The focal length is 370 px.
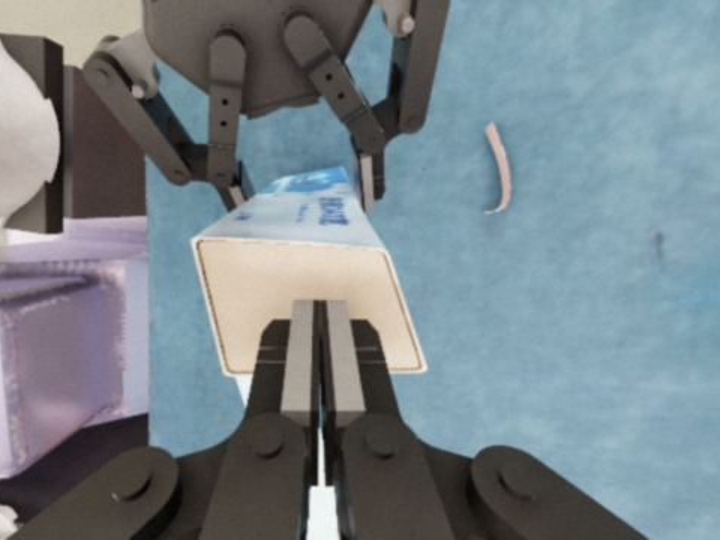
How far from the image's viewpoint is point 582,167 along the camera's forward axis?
30.7 cm

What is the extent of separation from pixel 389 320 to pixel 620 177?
0.280 m

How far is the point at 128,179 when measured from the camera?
0.406m

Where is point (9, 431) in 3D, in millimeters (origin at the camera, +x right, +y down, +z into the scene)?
(-373, 172, 354)

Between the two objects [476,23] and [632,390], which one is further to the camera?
[632,390]

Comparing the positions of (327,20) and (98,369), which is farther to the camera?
(98,369)

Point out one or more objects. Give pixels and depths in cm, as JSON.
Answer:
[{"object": "small pink strip", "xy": [503, 168], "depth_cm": 30.1}]

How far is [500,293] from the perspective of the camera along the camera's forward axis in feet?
1.069

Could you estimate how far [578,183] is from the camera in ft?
1.016

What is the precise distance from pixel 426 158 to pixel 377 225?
6.6 cm

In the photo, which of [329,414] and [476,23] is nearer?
[329,414]

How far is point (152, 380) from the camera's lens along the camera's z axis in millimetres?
355

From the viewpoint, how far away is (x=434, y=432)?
1.146ft

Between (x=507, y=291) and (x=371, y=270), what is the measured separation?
246 mm

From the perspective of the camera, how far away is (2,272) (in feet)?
1.352

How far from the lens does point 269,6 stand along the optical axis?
0.413ft

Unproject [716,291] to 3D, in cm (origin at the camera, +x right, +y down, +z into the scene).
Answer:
(26.5, 1.7, 31.9)

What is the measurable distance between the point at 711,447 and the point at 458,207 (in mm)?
281
